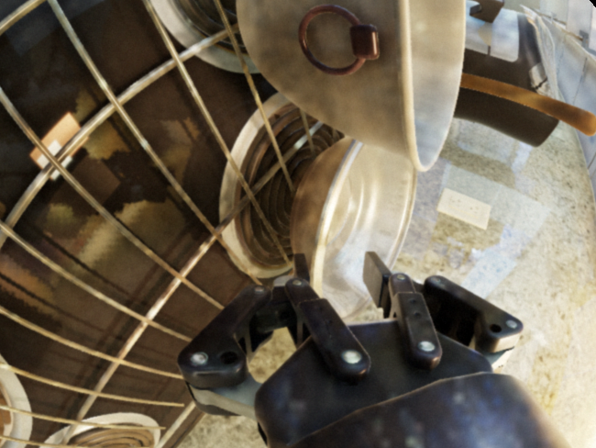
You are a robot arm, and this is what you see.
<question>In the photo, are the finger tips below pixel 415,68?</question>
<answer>yes</answer>
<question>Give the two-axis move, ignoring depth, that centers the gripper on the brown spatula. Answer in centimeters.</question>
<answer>right 20.4 centimeters, up 15.9 centimeters</answer>
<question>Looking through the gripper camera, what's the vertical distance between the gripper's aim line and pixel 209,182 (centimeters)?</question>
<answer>up 5.0 centimeters</answer>
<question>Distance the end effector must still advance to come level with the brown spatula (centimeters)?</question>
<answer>approximately 5.7 centimeters</answer>
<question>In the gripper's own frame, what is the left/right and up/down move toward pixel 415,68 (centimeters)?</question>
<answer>right 8.7 centimeters, up 15.8 centimeters</answer>
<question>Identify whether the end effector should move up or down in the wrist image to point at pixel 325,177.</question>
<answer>up</answer>
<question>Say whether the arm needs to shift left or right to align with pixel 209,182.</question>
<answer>left</answer>
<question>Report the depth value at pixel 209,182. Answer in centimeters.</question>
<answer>approximately 19.8 centimeters</answer>
